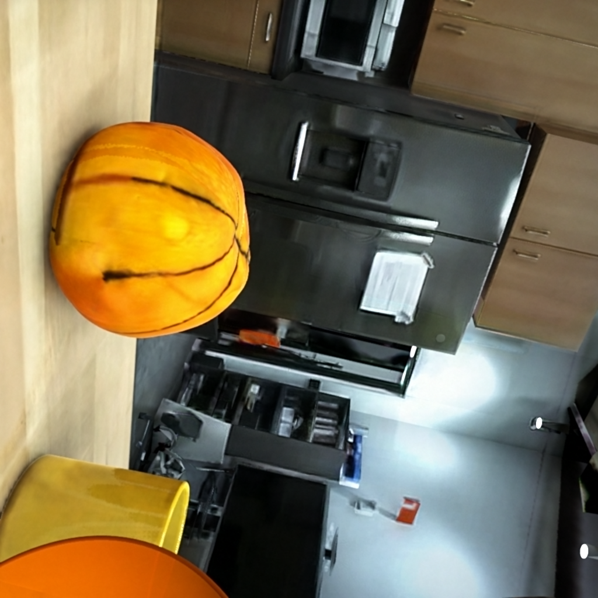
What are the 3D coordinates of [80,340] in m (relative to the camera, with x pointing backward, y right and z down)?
(-0.440, -0.159, 0.030)

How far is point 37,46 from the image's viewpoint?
29.8cm

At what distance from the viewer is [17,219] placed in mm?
315

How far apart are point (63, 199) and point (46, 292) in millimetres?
62

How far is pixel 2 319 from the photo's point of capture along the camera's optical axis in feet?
1.06

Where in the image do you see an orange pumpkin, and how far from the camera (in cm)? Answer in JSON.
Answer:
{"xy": [184, 264], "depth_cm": 34.3}

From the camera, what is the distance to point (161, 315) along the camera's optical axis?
360mm

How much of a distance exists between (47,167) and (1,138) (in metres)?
0.05

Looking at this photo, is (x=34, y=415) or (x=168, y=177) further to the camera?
(x=34, y=415)

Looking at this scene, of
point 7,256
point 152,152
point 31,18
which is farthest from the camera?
point 152,152

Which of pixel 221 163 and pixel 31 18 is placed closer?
pixel 31 18

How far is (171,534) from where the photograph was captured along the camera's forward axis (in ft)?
1.45

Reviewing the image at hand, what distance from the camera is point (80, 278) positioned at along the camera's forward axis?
336 millimetres

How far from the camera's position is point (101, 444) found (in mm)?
547

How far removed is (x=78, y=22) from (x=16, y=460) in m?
0.26

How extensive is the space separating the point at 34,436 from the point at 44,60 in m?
0.23

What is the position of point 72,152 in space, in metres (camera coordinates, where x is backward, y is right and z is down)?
(-0.361, -0.135, -0.087)

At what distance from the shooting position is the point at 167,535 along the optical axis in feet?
1.45
